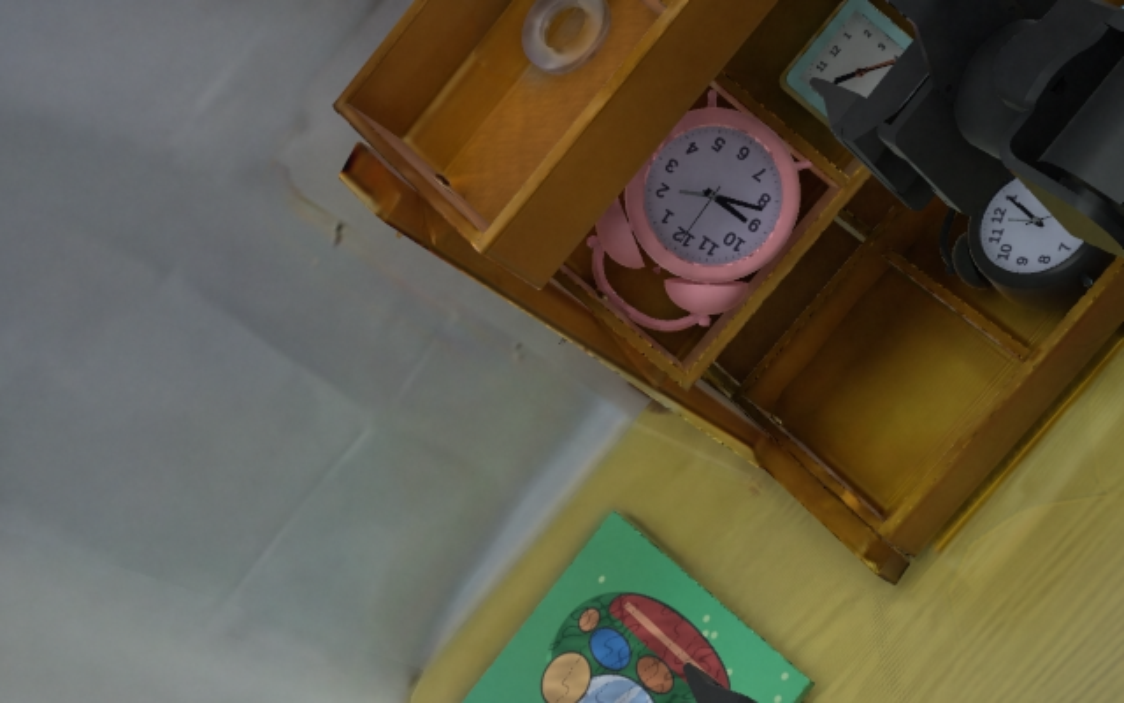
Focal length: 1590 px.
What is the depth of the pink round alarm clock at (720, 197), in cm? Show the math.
Actual size ≈ 12.4 cm
Edges: (625, 314), (774, 132)
Size in the image = √((774 − 625)² + (314 − 132)²) = 235 px
Depth = focal length × actual size / size in the image = 1590 × 12.4 / 235 = 83.9 cm
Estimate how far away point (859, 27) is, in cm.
83.2
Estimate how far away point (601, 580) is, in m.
1.06
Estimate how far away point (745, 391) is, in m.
1.02
